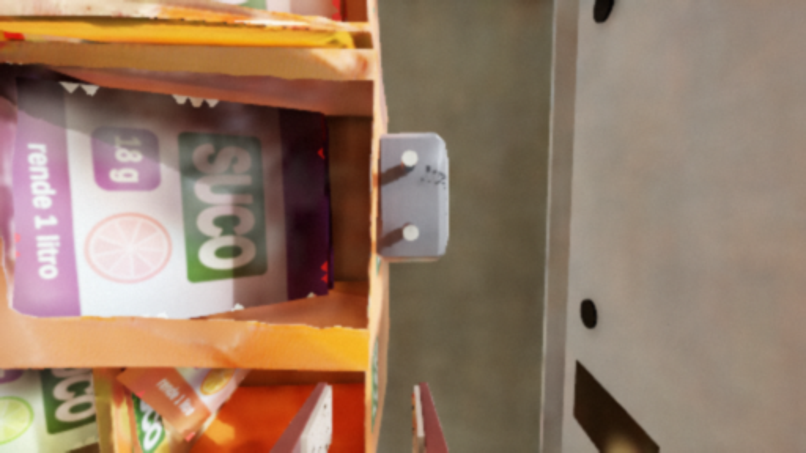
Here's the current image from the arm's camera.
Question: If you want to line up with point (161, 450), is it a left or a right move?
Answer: left

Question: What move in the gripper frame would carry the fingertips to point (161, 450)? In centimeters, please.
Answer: 10.3 to the left; 3.0 down; 2.5 forward

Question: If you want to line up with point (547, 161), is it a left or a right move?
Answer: right

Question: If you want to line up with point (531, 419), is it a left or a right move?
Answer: right

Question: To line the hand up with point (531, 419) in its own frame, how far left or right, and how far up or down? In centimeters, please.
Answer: 16.3 to the right; 14.6 down

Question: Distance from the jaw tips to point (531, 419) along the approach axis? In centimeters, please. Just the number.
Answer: 29.1

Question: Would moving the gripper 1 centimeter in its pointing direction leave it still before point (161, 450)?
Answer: Yes.

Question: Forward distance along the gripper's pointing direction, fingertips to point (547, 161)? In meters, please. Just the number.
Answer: 0.251

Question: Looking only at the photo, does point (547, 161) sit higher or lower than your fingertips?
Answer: Higher.

